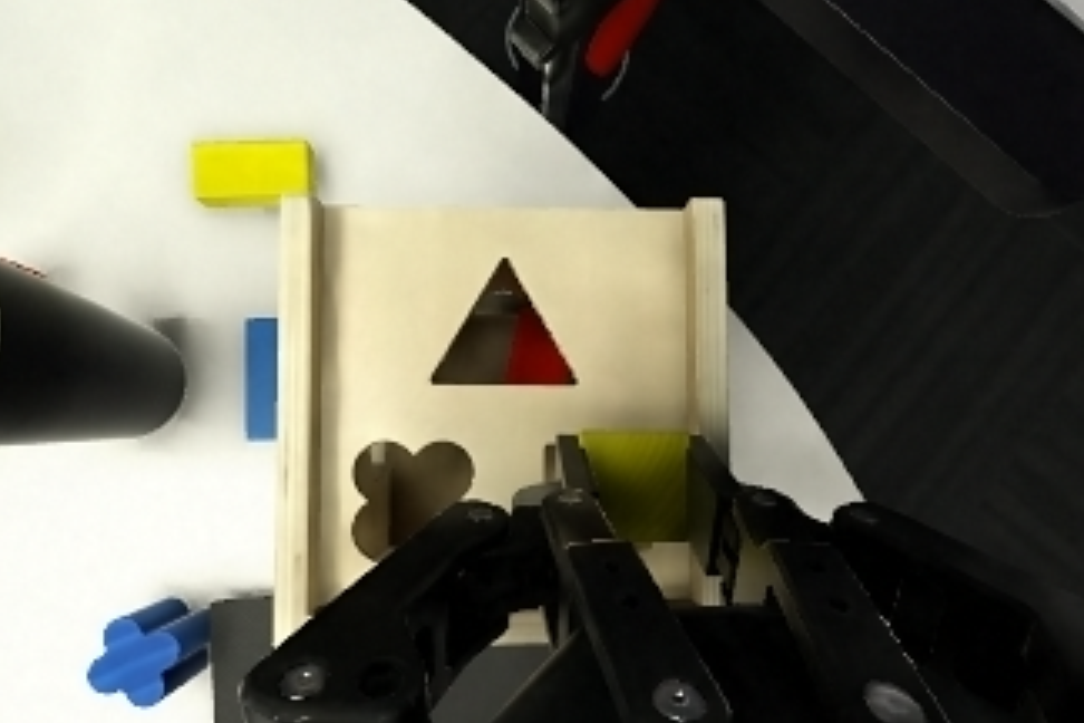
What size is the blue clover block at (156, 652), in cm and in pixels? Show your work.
Physical size ≈ 5.1 cm
Opposite edges: (103, 633), (203, 669)
Size in pixels = √((203 − 103)² + (669 − 633)²) = 106 px
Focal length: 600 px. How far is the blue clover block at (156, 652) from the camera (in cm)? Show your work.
Distance = focal length × physical size / size in pixels = 600 × 5.1 / 106 = 28.9 cm
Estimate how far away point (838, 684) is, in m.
0.074
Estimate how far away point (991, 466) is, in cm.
105.5
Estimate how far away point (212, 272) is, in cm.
32.6
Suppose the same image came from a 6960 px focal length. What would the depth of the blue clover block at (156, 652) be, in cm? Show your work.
Distance = focal length × physical size / size in pixels = 6960 × 5.1 / 106 = 334.9 cm
